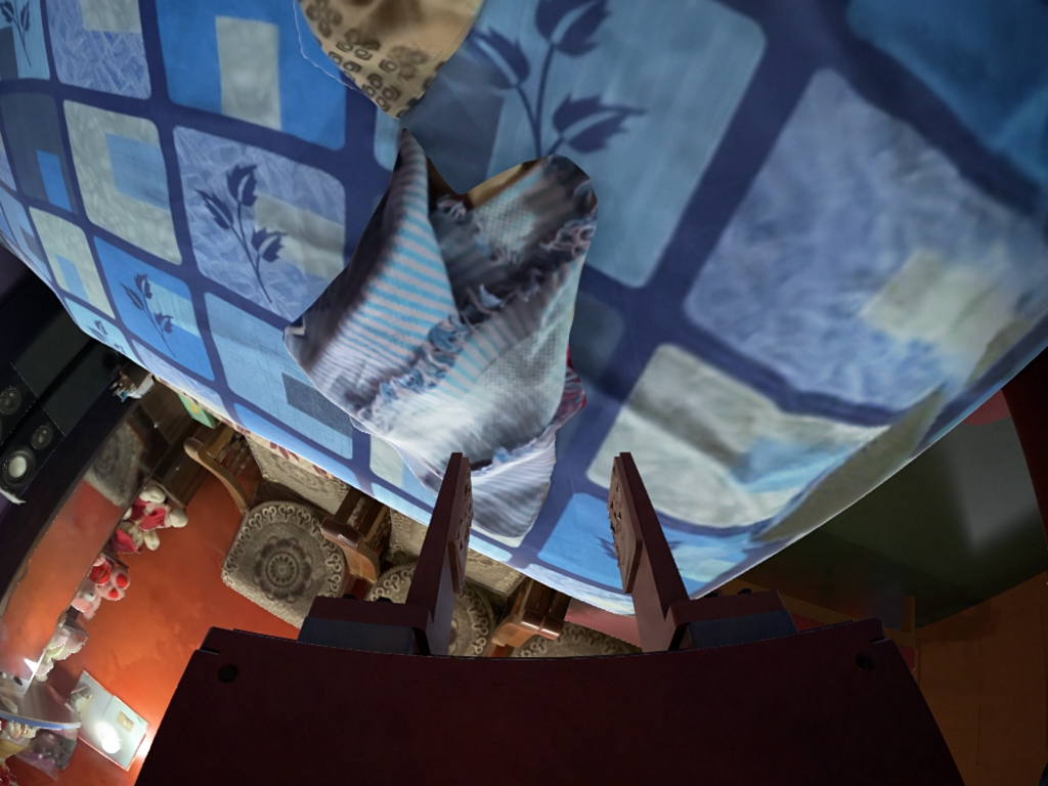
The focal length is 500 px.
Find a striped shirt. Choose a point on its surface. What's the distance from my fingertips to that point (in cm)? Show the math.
Where the fingertips would meet: at (541, 483), depth ≈ 16.1 cm
Striped shirt: at (452, 287), depth ≈ 31.3 cm
Ahead = object depth - fingertip depth = 31.3 - 16.1 = 15.2 cm
Right of the fingertips ≈ -5.1 cm
Down from the fingertips ≈ -9.7 cm
Total distance = √(ahead² + right² + down²) = √(15.2² + (-5.1)² + (-9.7)²) = 18.7 cm
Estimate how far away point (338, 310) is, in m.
0.306
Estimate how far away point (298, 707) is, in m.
0.068
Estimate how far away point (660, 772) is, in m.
0.060
